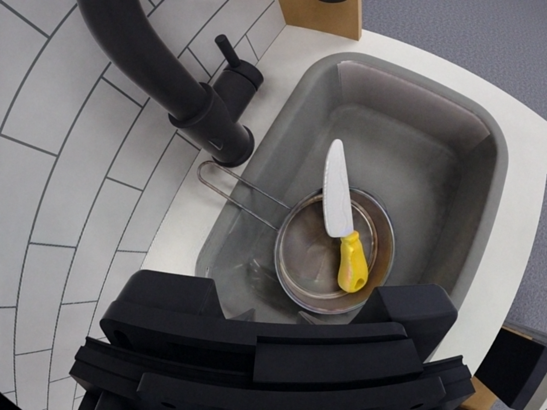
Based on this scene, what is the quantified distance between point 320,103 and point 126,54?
0.563ft

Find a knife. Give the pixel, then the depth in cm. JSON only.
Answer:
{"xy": [352, 273], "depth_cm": 19.1}

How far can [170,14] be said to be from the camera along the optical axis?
0.113 metres

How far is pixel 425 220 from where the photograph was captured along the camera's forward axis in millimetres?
208

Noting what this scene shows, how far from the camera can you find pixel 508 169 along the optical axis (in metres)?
0.137

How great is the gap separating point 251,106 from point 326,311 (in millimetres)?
175

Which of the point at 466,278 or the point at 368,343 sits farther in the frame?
the point at 466,278

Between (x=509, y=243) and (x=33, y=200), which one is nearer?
(x=33, y=200)

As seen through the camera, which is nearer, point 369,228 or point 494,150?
point 494,150

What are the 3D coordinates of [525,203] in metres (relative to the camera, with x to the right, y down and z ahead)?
(0.192, -0.001, 0.129)

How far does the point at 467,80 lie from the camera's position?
15.7 cm

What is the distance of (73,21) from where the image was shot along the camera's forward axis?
0.070m

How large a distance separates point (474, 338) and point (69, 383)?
349mm

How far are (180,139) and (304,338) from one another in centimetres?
17.5

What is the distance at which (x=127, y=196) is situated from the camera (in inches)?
6.19

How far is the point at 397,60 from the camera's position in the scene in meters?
0.177

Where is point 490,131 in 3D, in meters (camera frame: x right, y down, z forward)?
(0.168, -0.057, 0.143)

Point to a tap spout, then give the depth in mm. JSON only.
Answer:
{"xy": [123, 27], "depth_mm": 68}

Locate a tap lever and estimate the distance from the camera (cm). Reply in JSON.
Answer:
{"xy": [223, 46], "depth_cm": 13.0}

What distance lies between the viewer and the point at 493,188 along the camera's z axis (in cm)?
13.5
